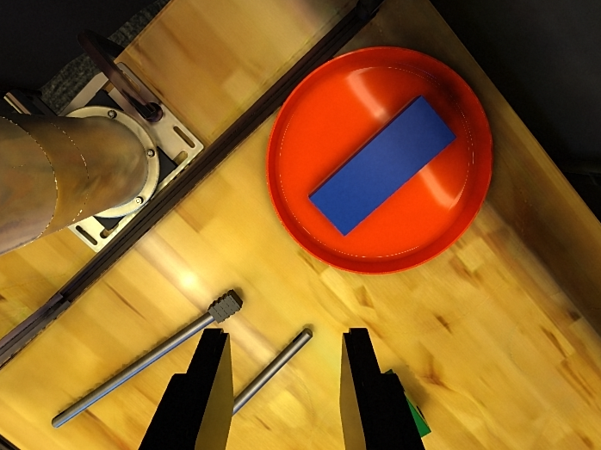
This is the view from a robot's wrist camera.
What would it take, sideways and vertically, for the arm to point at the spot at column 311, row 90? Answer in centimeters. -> Right by 1.9 centimeters / up by 9.4 centimeters.
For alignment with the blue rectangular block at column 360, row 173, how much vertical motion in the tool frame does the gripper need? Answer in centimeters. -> Up by 0.8 centimeters.
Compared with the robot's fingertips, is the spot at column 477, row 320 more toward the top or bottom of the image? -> Top.
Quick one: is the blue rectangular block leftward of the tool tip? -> No.
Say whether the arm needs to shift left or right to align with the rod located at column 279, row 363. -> Left.
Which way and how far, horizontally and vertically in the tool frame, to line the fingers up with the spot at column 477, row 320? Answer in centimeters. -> Right by 23.6 centimeters / down by 18.9 centimeters.
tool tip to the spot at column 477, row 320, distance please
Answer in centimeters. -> 41.7 centimeters.
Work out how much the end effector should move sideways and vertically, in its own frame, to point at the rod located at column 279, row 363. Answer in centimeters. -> Left by 1.9 centimeters / down by 23.6 centimeters.
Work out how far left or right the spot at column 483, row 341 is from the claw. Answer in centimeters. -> Right by 24.7 centimeters.
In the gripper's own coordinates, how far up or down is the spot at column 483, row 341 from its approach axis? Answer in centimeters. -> Down by 21.8 centimeters.
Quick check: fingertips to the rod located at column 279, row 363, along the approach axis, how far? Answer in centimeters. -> 26.5 centimeters.
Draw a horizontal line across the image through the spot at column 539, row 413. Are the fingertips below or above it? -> Above.
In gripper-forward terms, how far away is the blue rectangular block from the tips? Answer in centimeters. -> 27.0 centimeters.
